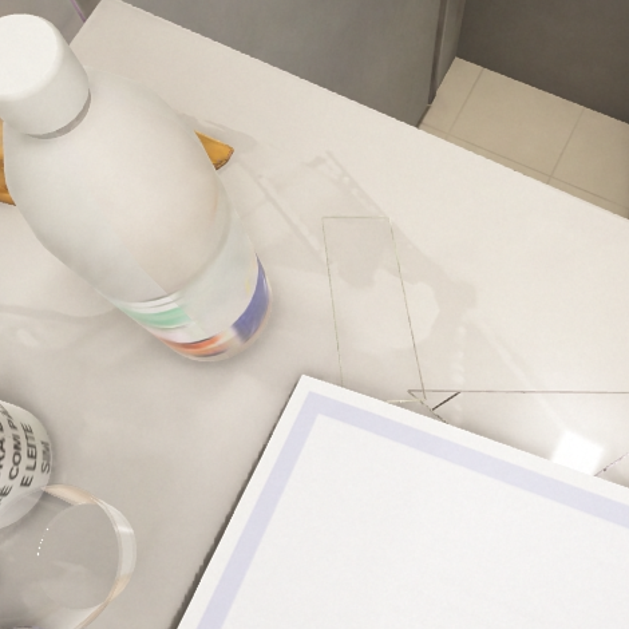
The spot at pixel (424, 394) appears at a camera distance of 16.9 in.
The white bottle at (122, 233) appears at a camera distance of 10.0 in.
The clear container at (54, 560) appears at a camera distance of 16.5 in.
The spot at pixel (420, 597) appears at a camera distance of 14.6 in.
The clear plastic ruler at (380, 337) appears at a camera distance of 17.4 in.
